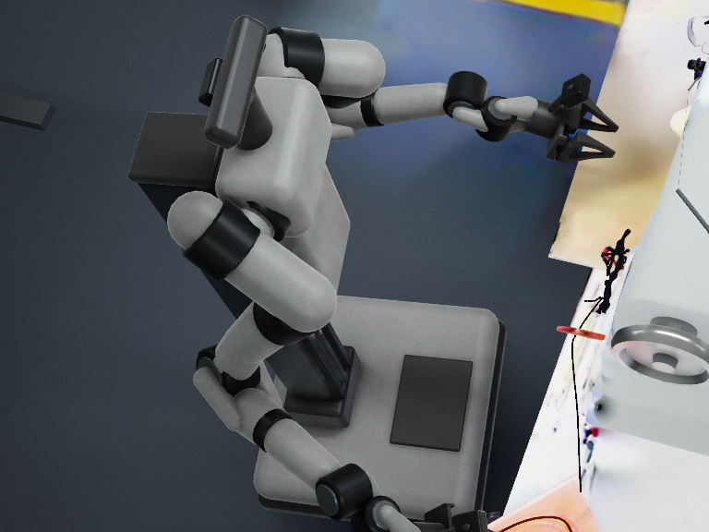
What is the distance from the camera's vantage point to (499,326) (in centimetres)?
268.7

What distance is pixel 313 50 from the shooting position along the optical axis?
1702 mm

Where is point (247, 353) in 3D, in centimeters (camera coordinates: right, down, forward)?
(-15.2, 12.5, 172.4)

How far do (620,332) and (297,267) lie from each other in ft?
1.393

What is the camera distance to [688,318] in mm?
1499

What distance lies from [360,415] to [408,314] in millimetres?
248

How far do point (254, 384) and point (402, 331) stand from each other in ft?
2.792

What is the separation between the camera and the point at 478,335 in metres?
2.593

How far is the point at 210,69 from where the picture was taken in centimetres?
151.0

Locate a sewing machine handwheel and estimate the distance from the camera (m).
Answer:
[687, 356], 1.460 m

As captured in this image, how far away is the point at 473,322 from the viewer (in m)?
2.607

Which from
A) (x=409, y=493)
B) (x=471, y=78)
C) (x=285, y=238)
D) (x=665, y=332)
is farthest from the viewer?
(x=409, y=493)

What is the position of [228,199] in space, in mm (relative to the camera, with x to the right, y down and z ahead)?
(-167, -88, 1596)

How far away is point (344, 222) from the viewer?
194.5 centimetres

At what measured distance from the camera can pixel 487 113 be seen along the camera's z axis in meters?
1.882

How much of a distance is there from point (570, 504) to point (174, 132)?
797 mm

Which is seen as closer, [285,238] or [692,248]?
[692,248]

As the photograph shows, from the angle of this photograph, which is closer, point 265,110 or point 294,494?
point 265,110
